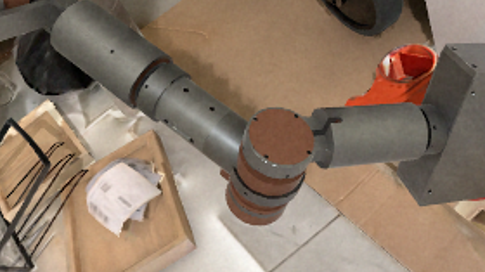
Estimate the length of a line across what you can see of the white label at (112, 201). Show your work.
Actual span ~ 8.9 cm
Edge pixels: (96, 219), (140, 173)
Apparent span = sqrt((140 - 96)**2 + (219 - 173)**2) = 64 px
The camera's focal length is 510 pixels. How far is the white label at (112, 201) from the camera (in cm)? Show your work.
Depth = focal length * actual span / apparent span = 510 * 8.9 / 64 = 70.9 cm
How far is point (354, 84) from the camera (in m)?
0.801
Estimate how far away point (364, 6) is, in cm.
79.0
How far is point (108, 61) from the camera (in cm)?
44.6
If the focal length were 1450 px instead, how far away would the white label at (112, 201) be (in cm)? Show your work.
Depth = focal length * actual span / apparent span = 1450 * 8.9 / 64 = 201.6 cm
